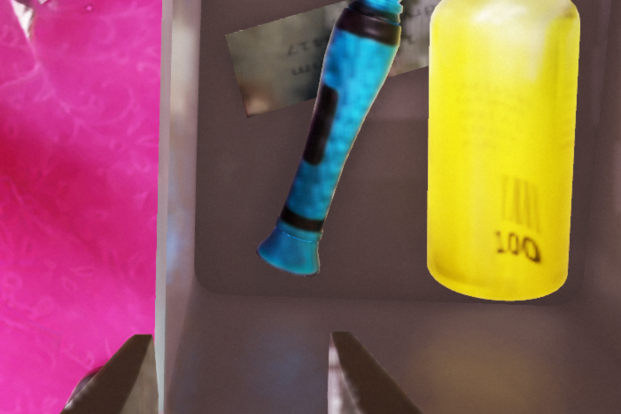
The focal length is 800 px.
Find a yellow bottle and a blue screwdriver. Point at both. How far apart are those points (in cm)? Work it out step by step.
Yellow bottle: pixel (525, 76), depth ≈ 17.8 cm
Blue screwdriver: pixel (375, 49), depth ≈ 19.4 cm
Difference across the image ≈ 3.2 cm
Depth difference = 19.4 − 17.8 = 1.6 cm
Total distance = √(difference across the image² + depth difference²) = √(3.2² + 1.6²) = 3.6 cm
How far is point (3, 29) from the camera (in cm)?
21.8
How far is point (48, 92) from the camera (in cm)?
22.1
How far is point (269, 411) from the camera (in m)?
0.167
